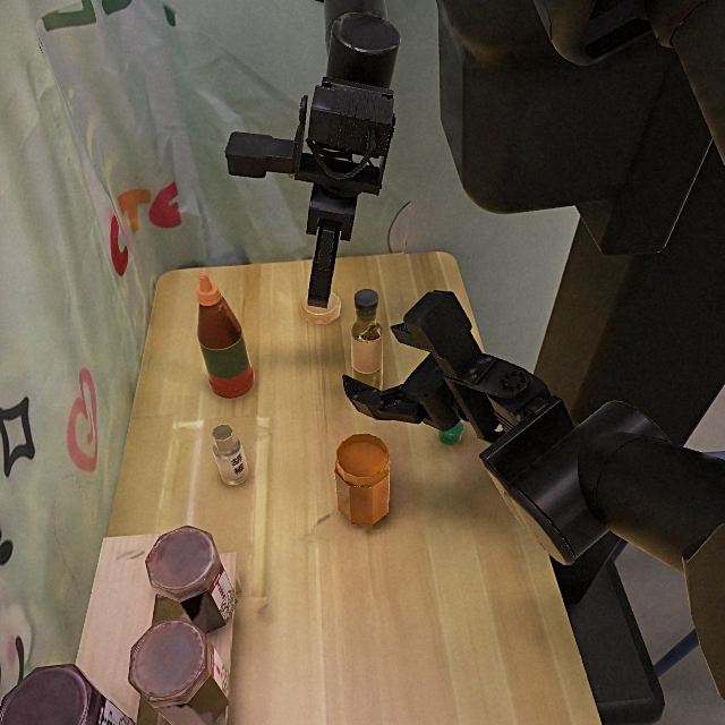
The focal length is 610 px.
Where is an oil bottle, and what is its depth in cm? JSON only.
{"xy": [361, 343], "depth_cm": 83.9}
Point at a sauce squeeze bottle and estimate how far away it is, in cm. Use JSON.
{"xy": [223, 335], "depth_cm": 83.9}
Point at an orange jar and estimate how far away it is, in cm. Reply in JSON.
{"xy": [356, 458], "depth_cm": 74.2}
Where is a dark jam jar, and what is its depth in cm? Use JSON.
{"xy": [214, 693], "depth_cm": 55.8}
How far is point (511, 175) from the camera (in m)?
0.476
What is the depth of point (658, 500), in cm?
37.6
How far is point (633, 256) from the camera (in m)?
0.582
